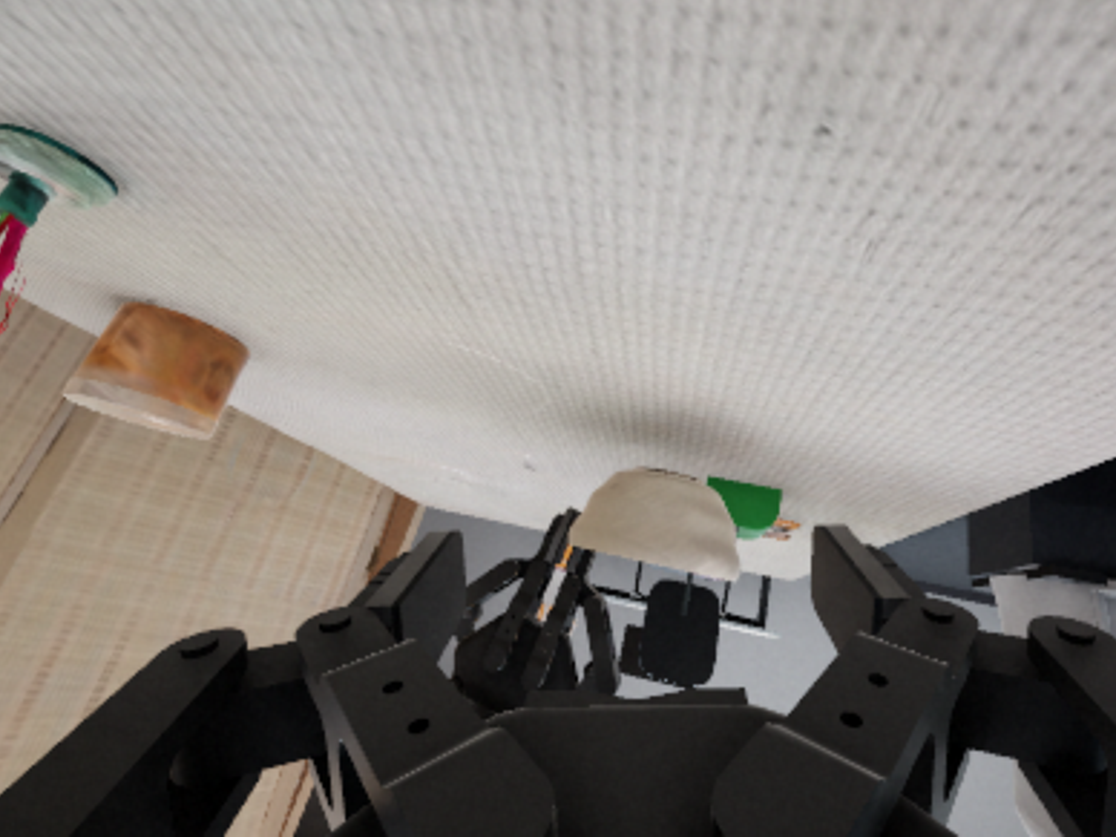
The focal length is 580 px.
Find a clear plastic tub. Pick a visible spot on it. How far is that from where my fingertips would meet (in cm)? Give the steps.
Where the fingertips would meet: at (638, 554), depth: about 14.9 cm
Clear plastic tub: at (208, 372), depth: about 39.4 cm
Forward = object depth - fingertip depth = 39.4 - 14.9 = 24.5 cm
Right of the fingertips: about -29.0 cm
Down from the fingertips: about -4.8 cm
Total distance = sqrt(forward^2 + right^2 + down^2) = sqrt(24.5^2 + (-29.0)^2 + (-4.8)^2) = 38.3 cm
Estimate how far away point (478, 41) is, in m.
0.148
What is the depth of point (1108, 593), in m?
0.544
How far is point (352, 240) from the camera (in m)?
0.253
